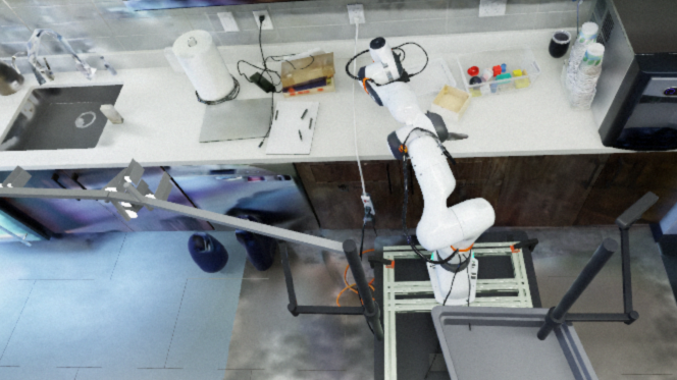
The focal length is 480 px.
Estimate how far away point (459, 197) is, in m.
2.341
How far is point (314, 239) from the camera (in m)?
1.096
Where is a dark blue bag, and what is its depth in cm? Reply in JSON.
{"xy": [212, 256], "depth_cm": 250.8}
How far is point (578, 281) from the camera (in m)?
1.157
